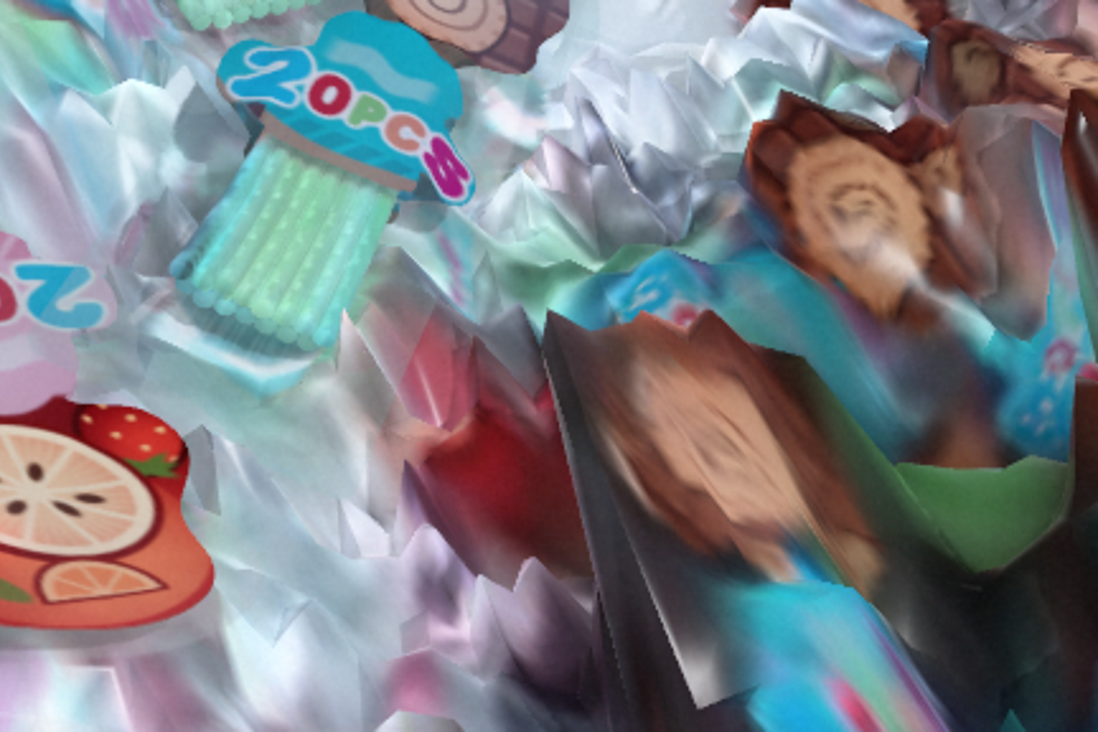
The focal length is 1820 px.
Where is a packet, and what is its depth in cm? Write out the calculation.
Position in the image: (296, 135)
Edge pixels: (189, 109), (458, 253)
Span in the image = √((458 − 189)² + (253 − 109)²) = 305 px
Actual span ≈ 5.4 cm
Depth = focal length × actual span / span in the image = 1820 × 5.4 / 305 = 32.2 cm
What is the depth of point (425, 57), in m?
0.347
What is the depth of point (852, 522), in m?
0.283
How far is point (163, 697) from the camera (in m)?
0.235
